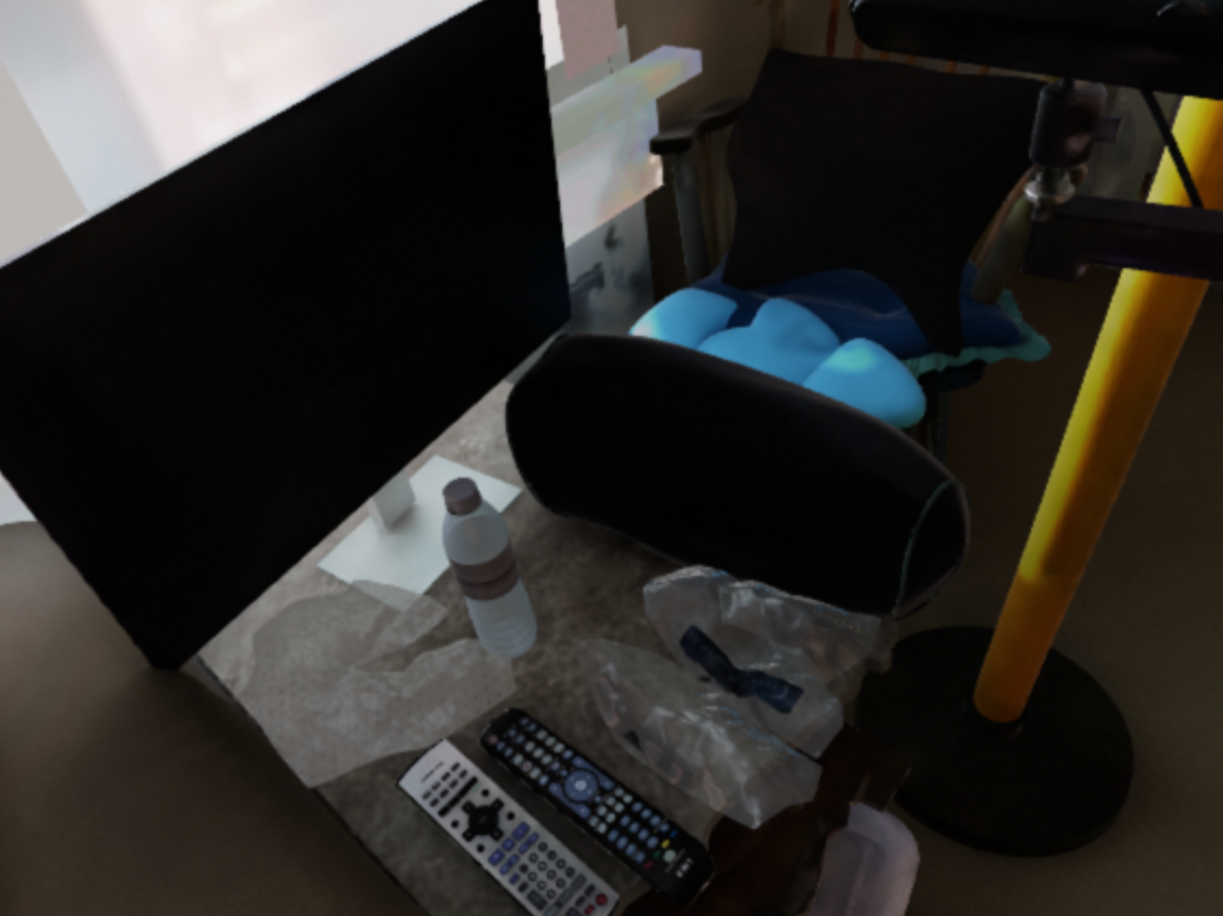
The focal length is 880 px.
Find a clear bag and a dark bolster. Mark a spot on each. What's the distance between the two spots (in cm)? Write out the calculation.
Clear bag: at (639, 716), depth ≈ 70.4 cm
Dark bolster: at (689, 478), depth ≈ 75.7 cm
Offset across the image ≈ 19.9 cm
Depth offset = 75.7 - 70.4 = 5.3 cm
Total distance = √(offset across the image² + depth offset²) = √(19.9² + 5.3²) = 20.6 cm
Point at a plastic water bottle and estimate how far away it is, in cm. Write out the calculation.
Pixel: (485, 559)
Opposite edges: (462, 592), (520, 571)
Apparent span = √((520 - 462)² + (592 - 571)²) = 62 px
True span ≈ 5.1 cm
Distance from the camera = focal length · true span / apparent span = 880 · 5.1 / 62 = 72.4 cm
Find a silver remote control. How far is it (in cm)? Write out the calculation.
Pixel: (552, 888)
Opposite edges: (484, 871), (533, 820)
Apparent span = √((533 - 484)² + (871 - 820)²) = 71 px
True span ≈ 5.2 cm
Distance from the camera = focal length · true span / apparent span = 880 · 5.2 / 71 = 64.5 cm
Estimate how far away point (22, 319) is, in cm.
52.5
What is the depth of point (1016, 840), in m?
1.131
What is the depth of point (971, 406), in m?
1.726
